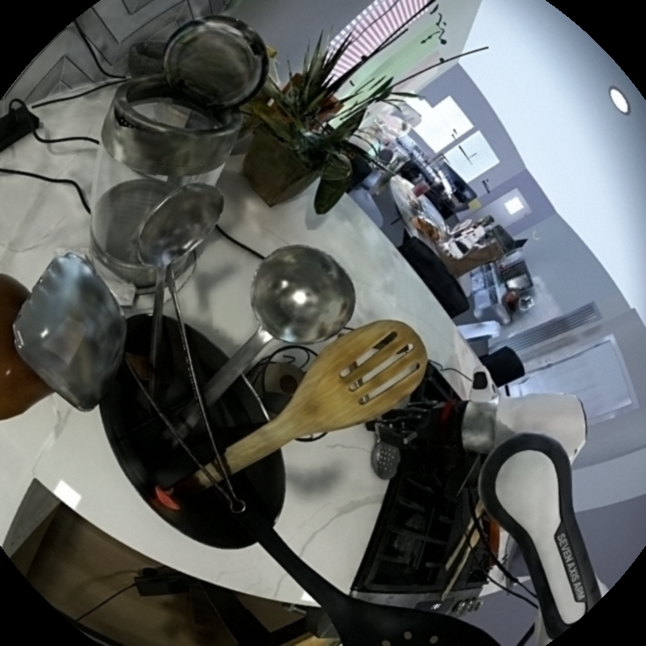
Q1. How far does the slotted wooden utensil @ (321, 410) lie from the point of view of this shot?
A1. approx. 181 mm

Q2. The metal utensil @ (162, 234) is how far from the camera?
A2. approx. 151 mm

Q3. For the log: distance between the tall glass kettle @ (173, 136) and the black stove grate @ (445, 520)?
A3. approx. 796 mm

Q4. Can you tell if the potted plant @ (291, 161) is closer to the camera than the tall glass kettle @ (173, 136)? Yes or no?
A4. no

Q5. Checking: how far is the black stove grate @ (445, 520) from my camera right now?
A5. approx. 475 mm

